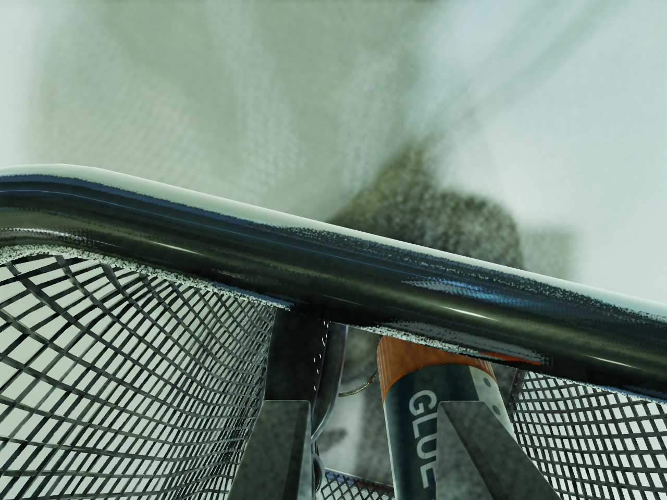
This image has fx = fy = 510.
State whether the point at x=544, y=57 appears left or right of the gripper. right
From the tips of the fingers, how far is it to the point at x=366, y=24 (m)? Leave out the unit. 0.106
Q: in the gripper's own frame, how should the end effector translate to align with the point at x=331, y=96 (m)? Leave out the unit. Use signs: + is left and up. (0.007, 0.069)
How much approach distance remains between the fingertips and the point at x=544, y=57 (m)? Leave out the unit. 0.057
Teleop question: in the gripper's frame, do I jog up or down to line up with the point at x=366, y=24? up
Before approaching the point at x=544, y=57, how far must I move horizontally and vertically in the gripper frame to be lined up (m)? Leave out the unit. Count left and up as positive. (-0.047, 0.077)
